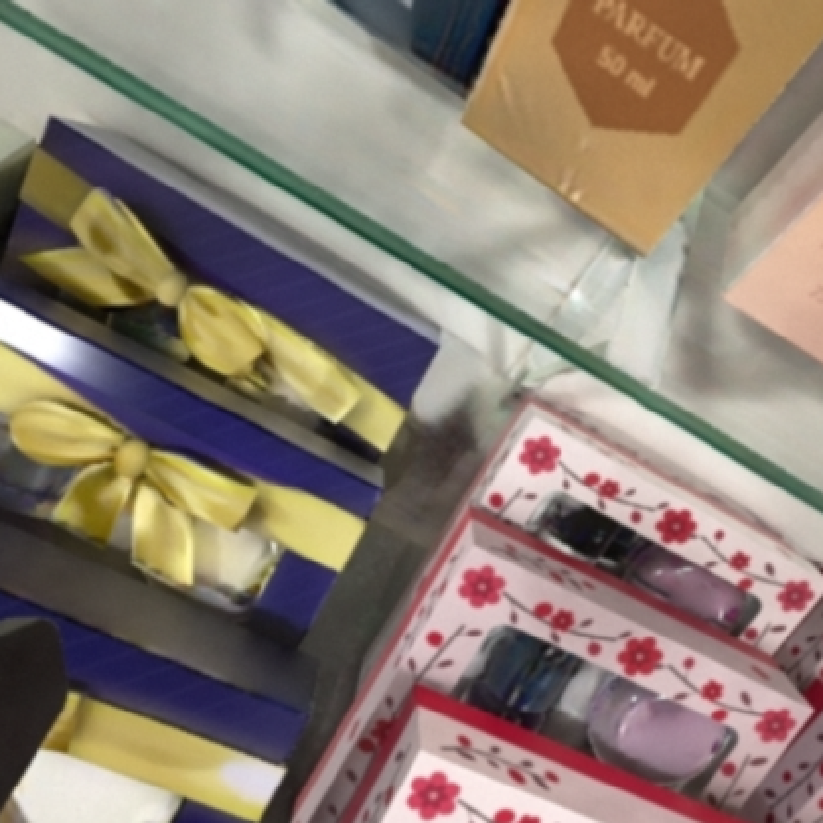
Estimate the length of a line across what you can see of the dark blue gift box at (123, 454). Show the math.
Actual span ≈ 7.9 cm
Edges: (81, 556), (165, 358)
Span in pixels = √((165 - 81)² + (556 - 358)²) = 215 px
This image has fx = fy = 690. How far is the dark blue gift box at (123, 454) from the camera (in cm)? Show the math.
Depth = focal length × actual span / span in pixels = 690 × 7.9 / 215 = 25.4 cm
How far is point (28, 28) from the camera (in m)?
0.144
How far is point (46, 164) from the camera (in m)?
0.253
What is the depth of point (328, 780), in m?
0.286
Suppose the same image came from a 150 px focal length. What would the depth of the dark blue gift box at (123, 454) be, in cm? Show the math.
Depth = focal length × actual span / span in pixels = 150 × 7.9 / 215 = 5.5 cm
